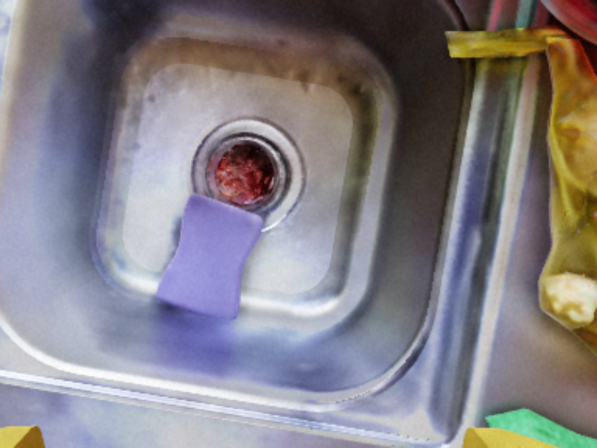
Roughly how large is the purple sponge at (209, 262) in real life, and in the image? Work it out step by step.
Real size: about 10.1 cm
Edge pixels: (193, 312), (229, 205)
Apparent size = sqrt((229 - 193)^2 + (312 - 205)^2) = 113 px
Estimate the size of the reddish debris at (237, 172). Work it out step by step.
Real size: about 5.6 cm
Edge pixels: (217, 167), (273, 183)
Apparent size = sqrt((273 - 217)^2 + (183 - 167)^2) = 58 px
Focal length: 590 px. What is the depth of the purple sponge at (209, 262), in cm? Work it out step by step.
Distance from the camera = focal length * real size / apparent size = 590 * 10.1 / 113 = 52.7 cm
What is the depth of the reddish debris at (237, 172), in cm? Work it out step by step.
Distance from the camera = focal length * real size / apparent size = 590 * 5.6 / 58 = 57.0 cm
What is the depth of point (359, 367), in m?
0.420
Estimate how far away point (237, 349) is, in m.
0.459
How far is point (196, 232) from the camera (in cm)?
52.4
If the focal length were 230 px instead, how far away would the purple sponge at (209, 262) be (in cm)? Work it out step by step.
Distance from the camera = focal length * real size / apparent size = 230 * 10.1 / 113 = 20.6 cm
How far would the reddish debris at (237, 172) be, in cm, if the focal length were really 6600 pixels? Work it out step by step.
Distance from the camera = focal length * real size / apparent size = 6600 * 5.6 / 58 = 637.2 cm
